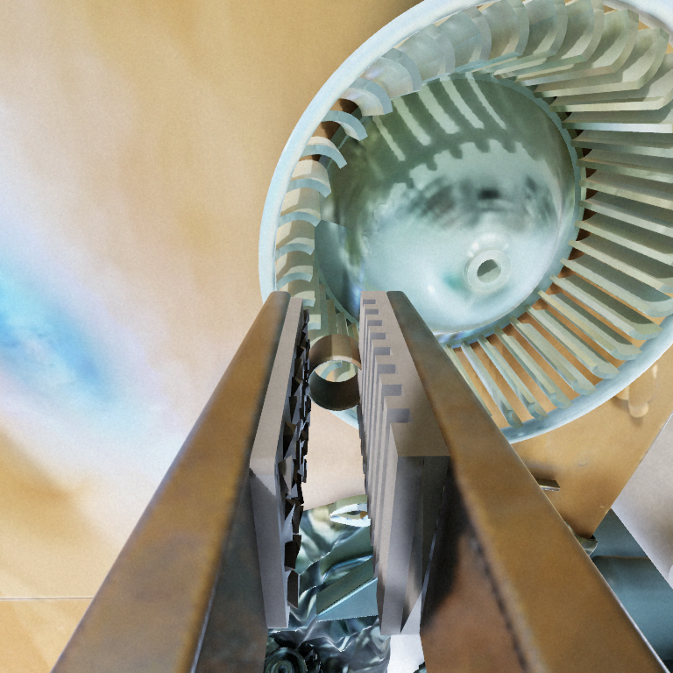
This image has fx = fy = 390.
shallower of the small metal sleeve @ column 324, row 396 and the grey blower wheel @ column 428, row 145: The small metal sleeve
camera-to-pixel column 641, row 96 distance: 113 millimeters
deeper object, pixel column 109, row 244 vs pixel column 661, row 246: Pixel column 109, row 244
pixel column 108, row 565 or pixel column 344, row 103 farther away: Pixel column 108, row 565
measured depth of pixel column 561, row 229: 174 millimeters
